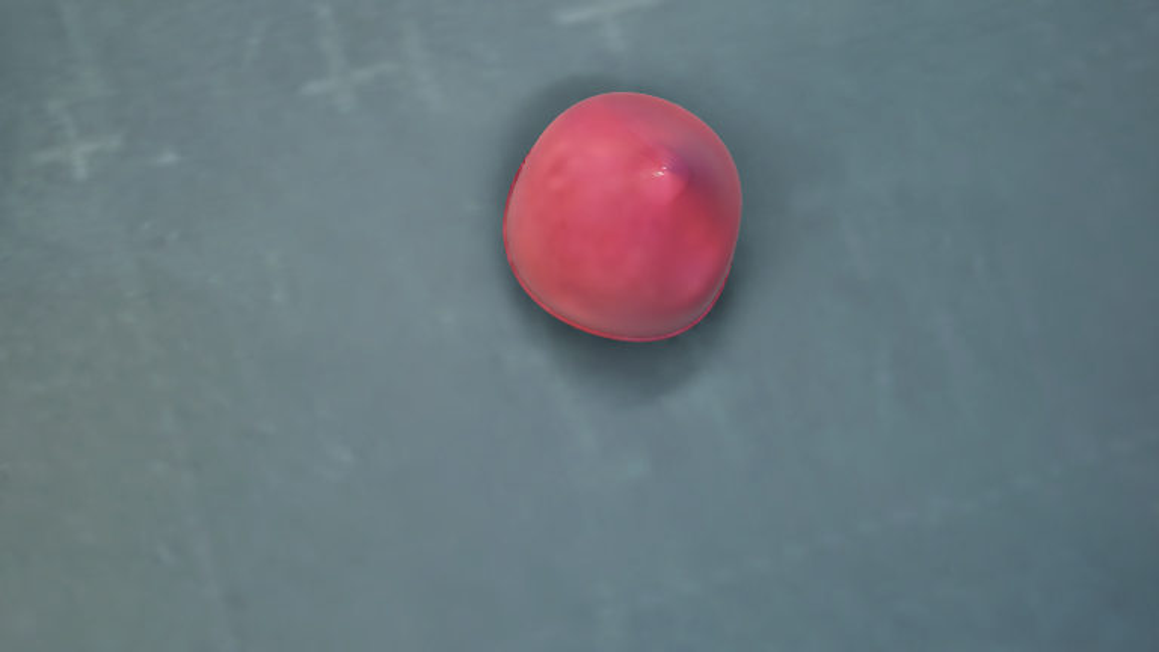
How wide is the red rounded toy from the gripper's point of view? (Unit: meters) Answer: 0.039
